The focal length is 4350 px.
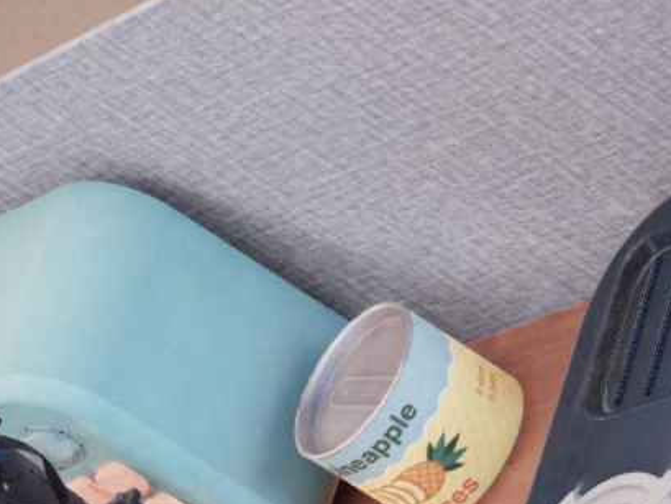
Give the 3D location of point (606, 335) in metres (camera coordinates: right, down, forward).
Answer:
(0.092, 0.028, 1.477)

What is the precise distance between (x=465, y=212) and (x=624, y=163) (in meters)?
0.09

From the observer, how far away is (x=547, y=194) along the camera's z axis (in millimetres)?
1561

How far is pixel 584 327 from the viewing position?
1.49 meters

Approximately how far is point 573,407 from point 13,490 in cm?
19.6

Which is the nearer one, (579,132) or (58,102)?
(579,132)

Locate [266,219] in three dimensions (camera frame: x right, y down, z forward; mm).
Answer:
(-26, -12, 1643)

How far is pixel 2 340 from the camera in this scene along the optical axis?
161.5 centimetres

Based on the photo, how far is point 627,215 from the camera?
61.28 inches

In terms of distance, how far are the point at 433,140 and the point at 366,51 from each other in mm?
55

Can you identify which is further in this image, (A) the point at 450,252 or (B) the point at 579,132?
(A) the point at 450,252

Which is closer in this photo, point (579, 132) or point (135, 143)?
point (579, 132)

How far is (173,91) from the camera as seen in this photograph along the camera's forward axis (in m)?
1.58

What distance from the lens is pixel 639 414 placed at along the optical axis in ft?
4.69

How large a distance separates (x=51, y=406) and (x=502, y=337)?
6.91 inches

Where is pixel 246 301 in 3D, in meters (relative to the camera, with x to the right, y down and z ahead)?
(-0.034, 0.019, 1.647)

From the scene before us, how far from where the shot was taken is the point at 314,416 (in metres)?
1.61

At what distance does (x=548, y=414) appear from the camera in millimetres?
1578

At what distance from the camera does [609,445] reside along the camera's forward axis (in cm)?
143.4

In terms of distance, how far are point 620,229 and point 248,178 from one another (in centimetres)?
14.7

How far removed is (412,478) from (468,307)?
0.332ft
